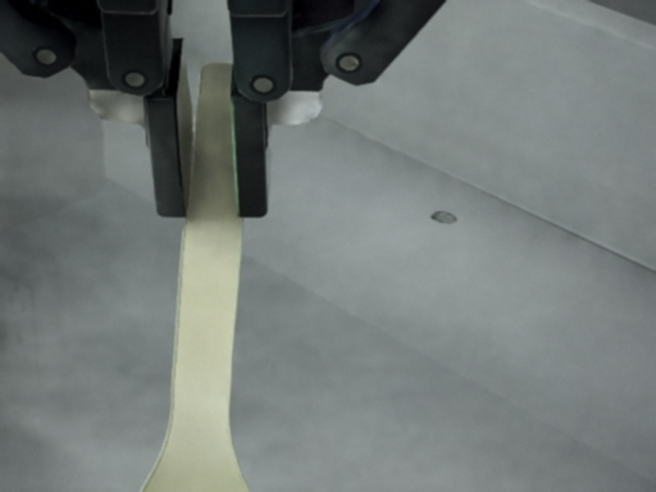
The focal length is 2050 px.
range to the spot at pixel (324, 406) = 79.8 cm
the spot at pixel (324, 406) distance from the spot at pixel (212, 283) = 34.9 cm
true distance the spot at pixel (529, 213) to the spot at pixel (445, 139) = 5.9 cm
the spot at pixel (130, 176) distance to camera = 97.7 cm
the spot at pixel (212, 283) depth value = 45.3 cm
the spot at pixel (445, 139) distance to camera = 97.6 cm
